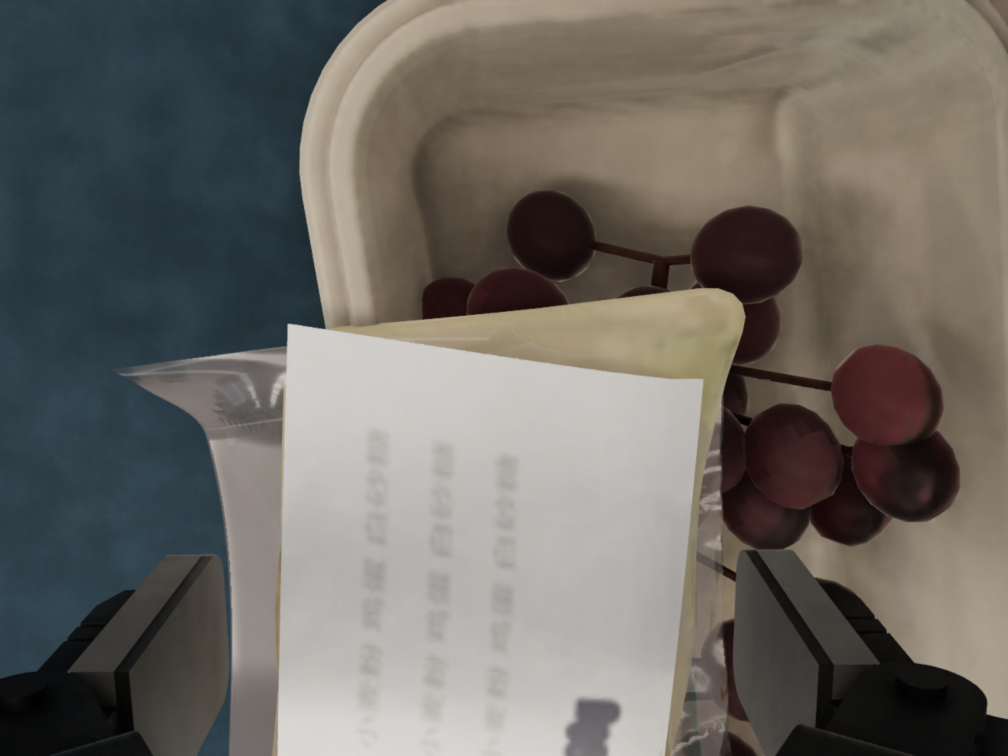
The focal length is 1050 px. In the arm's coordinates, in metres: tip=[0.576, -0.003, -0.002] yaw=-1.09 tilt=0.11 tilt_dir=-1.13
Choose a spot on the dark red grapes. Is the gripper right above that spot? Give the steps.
Dark red grapes: at (790, 454)
Where the gripper would land: (469, 557)
Offset right in the picture ≈ 0.058 m
Offset up in the picture ≈ 0.012 m
Picture right, in the arm's axes = (cos(yaw), sin(yaw)) = (cos(-1.09), sin(-1.09)) = (0.462, -0.887)
Picture up, in the arm's axes = (-sin(yaw), cos(yaw)) = (0.887, 0.462)
Move = offset right × picture right + offset up × picture up = 0.058 × (0.462, -0.887) + 0.012 × (0.887, 0.462) = (0.037, -0.046) m
Goal = tip + move = (0.576, -0.003) + (0.037, -0.046) = (0.613, -0.049) m
Length of the move = √(0.037² + (-0.046)²) = 0.059 m
Lined up (within 0.02 m)? 0.059 ≥ 0.02, so no
